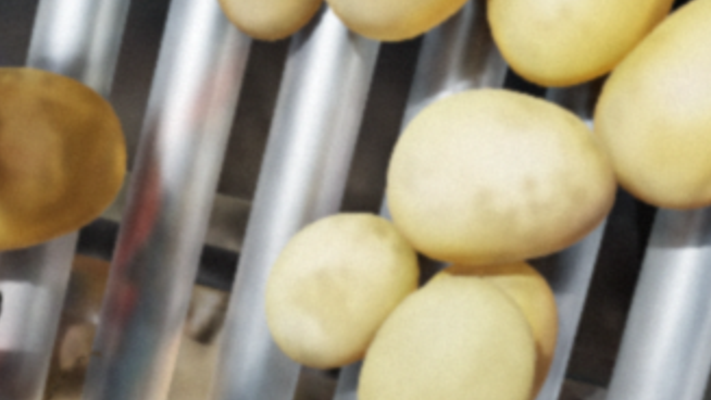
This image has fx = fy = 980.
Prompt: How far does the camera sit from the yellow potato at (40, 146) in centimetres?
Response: 20

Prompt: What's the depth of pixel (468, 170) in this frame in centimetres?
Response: 19

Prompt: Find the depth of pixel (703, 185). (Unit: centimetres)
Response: 20

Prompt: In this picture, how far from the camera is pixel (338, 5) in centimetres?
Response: 20

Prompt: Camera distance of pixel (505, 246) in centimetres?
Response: 20

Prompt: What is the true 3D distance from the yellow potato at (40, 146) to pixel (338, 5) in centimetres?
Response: 7

